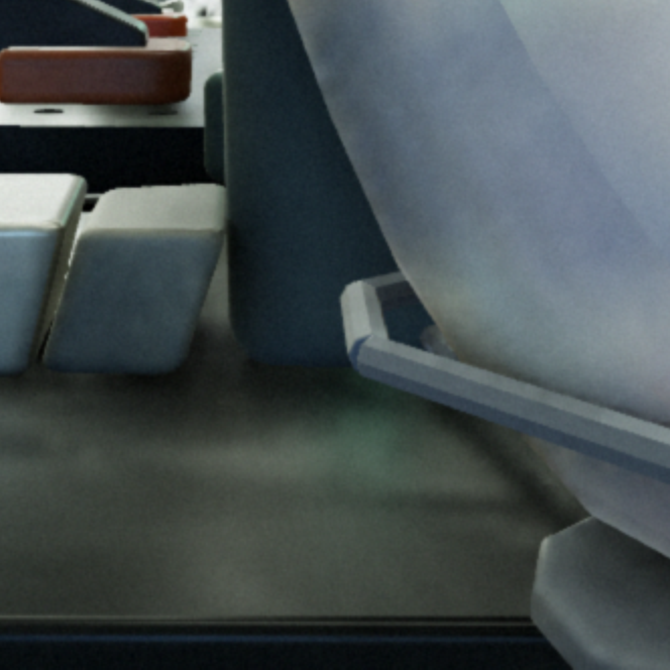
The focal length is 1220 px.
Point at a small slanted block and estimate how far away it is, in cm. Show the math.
Position in the image: (158, 233)
Edge pixels: (70, 259), (205, 297)
Size in the image = sqrt((205 - 70)^2 + (297 - 259)^2) = 140 px
Real size: about 1.5 cm
Distance = focal length * real size / size in the image = 1220 * 1.5 / 140 = 13.1 cm
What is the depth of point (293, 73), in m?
0.127
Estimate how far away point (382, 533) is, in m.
0.096
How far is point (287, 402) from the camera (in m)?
0.124
